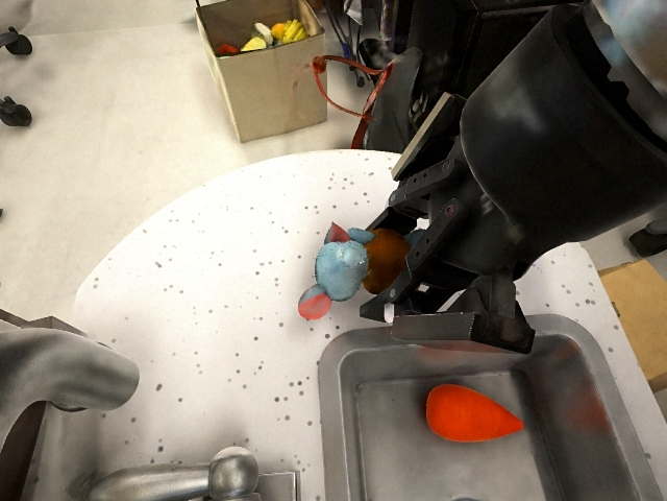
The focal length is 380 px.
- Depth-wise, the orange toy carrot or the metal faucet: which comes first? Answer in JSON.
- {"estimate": "metal faucet"}
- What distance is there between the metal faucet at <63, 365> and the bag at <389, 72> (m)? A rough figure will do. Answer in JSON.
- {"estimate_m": 0.80}
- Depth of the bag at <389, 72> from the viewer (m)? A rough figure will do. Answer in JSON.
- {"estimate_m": 0.77}
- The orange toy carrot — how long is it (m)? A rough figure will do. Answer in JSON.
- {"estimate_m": 0.06}
